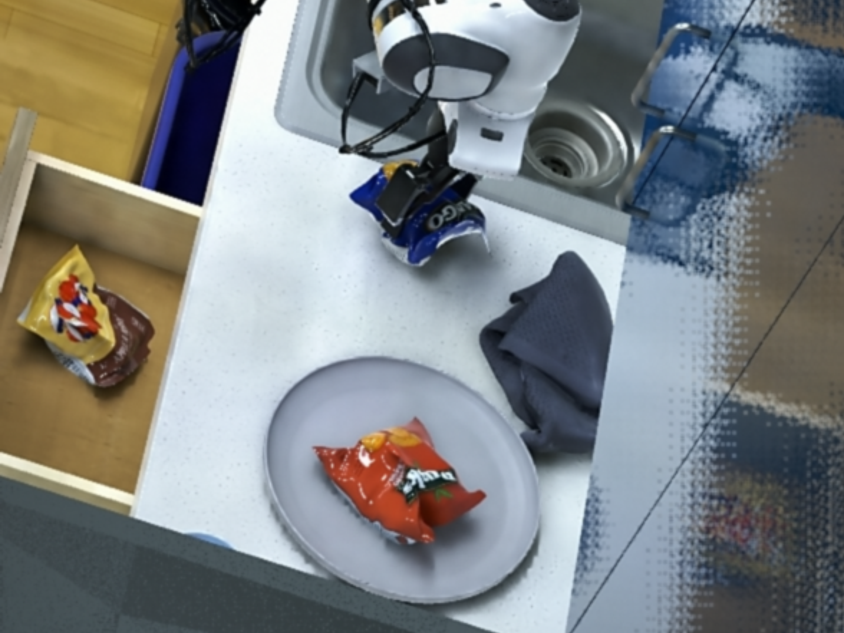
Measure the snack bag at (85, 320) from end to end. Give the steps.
Actual size ≈ 12.0 cm
Endpoints: (43, 278), (133, 368)
Size in pixels = sqrt((133 - 43)^2 + (368 - 278)^2) = 127 px
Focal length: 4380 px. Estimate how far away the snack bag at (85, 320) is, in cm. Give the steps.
Distance = focal length * actual size / size in pixels = 4380 * 12.0 / 127 = 413.9 cm
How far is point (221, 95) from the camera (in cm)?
478.9
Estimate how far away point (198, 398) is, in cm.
397.3
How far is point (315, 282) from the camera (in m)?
4.100
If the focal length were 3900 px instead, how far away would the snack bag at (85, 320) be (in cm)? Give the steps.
Distance = focal length * actual size / size in pixels = 3900 * 12.0 / 127 = 368.5 cm
